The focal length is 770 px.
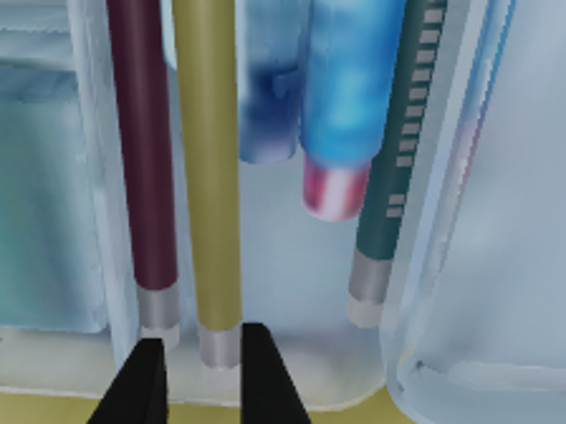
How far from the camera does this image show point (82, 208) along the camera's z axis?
107 mm

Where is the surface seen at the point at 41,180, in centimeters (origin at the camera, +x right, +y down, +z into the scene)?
(-3.3, -0.4, 10.3)

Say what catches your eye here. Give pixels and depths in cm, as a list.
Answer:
- yellow pencil (216, 160): 10.1 cm

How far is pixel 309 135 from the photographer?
0.341 feet

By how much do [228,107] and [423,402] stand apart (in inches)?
2.56

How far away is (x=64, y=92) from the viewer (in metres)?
0.098

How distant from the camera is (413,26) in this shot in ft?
0.319

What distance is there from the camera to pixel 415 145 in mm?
109

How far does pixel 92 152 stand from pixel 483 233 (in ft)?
0.193

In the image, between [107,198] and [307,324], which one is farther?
[307,324]

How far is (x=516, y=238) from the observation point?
118 millimetres

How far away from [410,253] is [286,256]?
0.098 feet

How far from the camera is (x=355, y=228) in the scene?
0.127 metres

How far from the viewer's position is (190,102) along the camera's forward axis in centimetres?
9.6

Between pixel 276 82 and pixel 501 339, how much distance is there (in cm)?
6.4

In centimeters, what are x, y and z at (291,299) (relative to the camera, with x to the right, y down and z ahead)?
(0.1, 1.6, 13.8)
